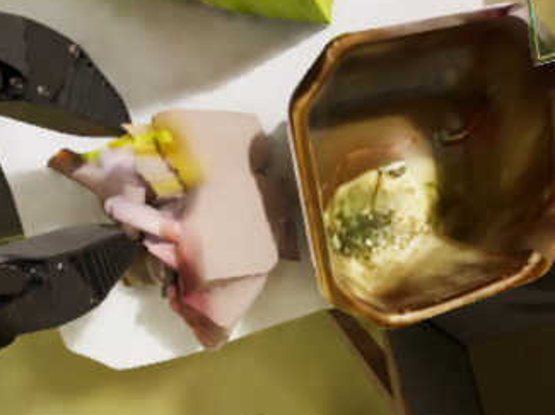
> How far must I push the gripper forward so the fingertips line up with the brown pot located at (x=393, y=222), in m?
0.061 m
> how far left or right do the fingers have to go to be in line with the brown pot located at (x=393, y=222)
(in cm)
13.2 cm right
